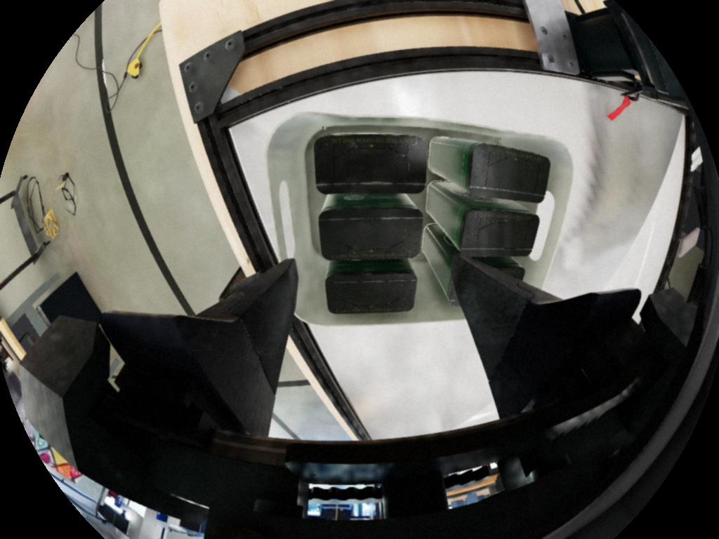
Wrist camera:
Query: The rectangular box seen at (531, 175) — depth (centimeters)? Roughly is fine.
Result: I'd say 12cm.
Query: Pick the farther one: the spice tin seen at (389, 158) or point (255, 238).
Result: Probably point (255, 238).
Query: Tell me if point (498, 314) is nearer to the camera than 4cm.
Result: no
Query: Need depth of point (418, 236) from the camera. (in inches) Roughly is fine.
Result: 6in from the camera.
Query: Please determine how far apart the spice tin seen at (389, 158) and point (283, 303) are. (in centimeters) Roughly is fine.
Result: Straight line: 9cm.
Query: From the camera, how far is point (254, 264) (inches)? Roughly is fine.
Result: Close to 9in.
